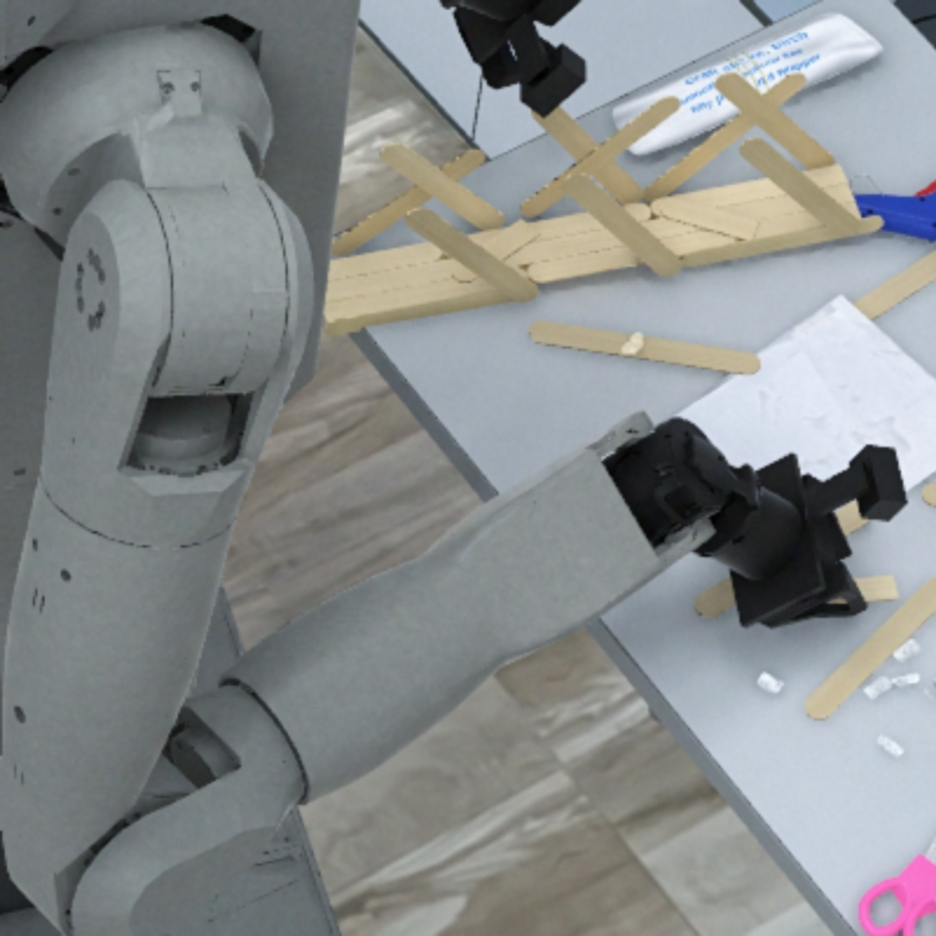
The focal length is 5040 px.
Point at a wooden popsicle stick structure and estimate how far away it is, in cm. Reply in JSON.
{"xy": [761, 221], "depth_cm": 355.0}
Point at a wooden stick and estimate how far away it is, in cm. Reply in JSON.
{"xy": [869, 656], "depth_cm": 337.1}
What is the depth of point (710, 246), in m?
3.53
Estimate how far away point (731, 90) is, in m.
3.49
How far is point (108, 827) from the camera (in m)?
2.96
